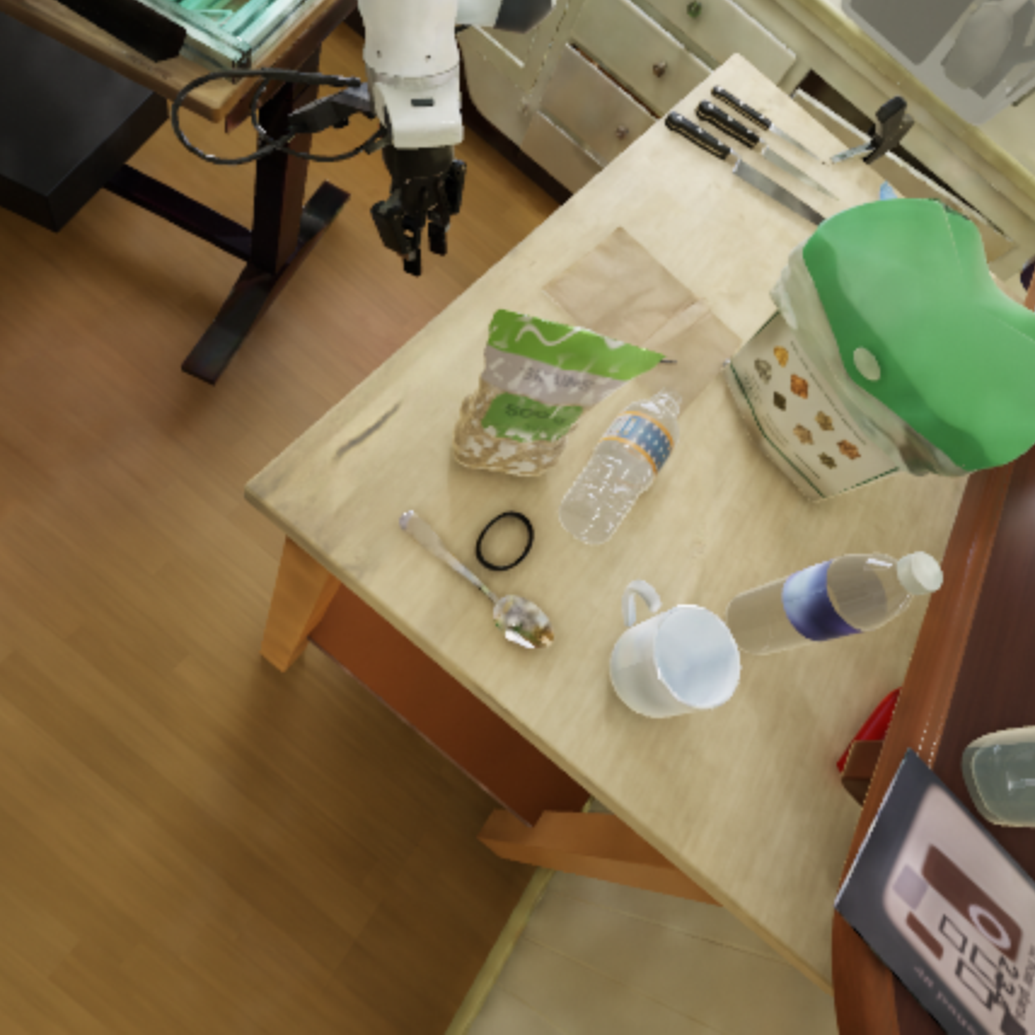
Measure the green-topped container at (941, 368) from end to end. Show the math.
Physical size ≈ 25.9 cm
Endpoints: (794, 247), (975, 471)
Size in the image = √((975 − 794)² + (471 − 247)²) = 288 px
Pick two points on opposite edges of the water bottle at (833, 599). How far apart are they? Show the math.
Physical size ≈ 6.1 cm
Endpoints: (824, 561), (843, 635)
Size in the image = √((843 − 824)² + (635 − 561)²) = 76 px
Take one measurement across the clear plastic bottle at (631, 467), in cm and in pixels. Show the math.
Physical size ≈ 6.3 cm
Endpoints: (597, 445), (652, 481)
Size in the image = √((652 − 597)² + (481 − 445)²) = 66 px
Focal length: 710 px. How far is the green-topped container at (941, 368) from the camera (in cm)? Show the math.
Depth = focal length × physical size ÷ size in the image = 710 × 25.9 ÷ 288 = 63.9 cm
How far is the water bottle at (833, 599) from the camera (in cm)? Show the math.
Depth = focal length × physical size ÷ size in the image = 710 × 6.1 ÷ 76 = 57.0 cm
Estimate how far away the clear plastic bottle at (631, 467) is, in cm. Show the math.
Depth = focal length × physical size ÷ size in the image = 710 × 6.3 ÷ 66 = 67.8 cm
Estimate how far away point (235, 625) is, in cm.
136.6
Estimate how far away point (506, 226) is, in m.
2.046
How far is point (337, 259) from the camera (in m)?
1.792
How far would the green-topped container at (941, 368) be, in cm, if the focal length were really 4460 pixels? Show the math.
Depth = focal length × physical size ÷ size in the image = 4460 × 25.9 ÷ 288 = 401.1 cm
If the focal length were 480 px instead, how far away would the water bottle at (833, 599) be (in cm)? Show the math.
Depth = focal length × physical size ÷ size in the image = 480 × 6.1 ÷ 76 = 38.5 cm
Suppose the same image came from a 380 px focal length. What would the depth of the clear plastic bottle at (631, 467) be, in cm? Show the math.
Depth = focal length × physical size ÷ size in the image = 380 × 6.3 ÷ 66 = 36.3 cm
